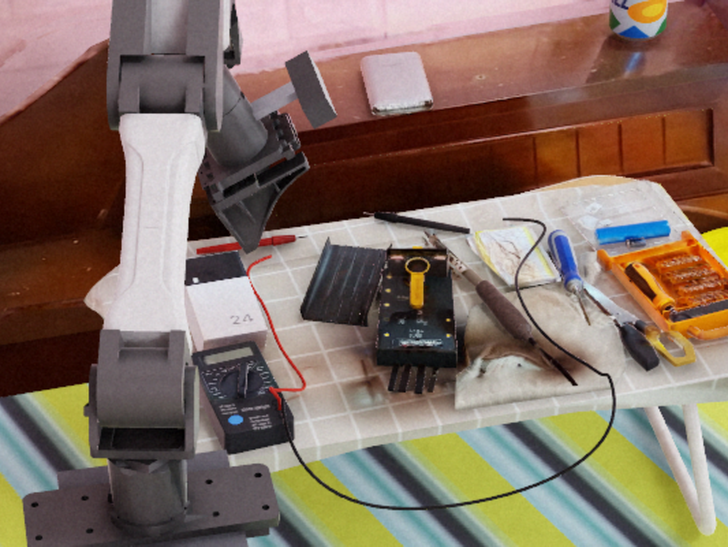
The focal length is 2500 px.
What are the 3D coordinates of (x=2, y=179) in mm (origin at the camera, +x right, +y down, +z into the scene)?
(-392, -101, 2699)

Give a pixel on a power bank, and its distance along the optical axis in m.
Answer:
(404, 73), 2.670 m

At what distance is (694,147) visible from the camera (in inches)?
109.40

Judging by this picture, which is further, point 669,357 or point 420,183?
point 420,183

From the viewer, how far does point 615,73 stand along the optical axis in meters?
2.693

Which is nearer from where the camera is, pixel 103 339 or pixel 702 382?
pixel 103 339

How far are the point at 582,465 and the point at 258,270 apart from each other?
1.270 ft

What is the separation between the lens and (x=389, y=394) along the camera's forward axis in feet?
7.439

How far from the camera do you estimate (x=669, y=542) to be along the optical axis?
7.936 feet

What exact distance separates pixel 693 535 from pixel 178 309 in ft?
2.330

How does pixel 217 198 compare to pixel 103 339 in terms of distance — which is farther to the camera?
pixel 217 198

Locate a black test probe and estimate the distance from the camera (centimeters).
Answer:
(402,219), 248.1 centimeters

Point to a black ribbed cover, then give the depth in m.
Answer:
(333, 298), 2.384 m

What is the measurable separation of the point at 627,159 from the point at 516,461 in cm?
42.2

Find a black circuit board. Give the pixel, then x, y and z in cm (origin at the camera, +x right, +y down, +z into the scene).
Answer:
[411,271], at (4.6, -0.2, 238.0)

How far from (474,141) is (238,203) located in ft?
1.294

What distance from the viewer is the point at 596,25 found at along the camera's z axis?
2.776 meters

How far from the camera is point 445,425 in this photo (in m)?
2.233

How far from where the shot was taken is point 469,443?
100.20 inches

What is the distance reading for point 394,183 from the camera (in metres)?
2.705

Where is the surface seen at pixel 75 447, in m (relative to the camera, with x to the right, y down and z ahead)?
(-0.295, 0.178, 2.550)
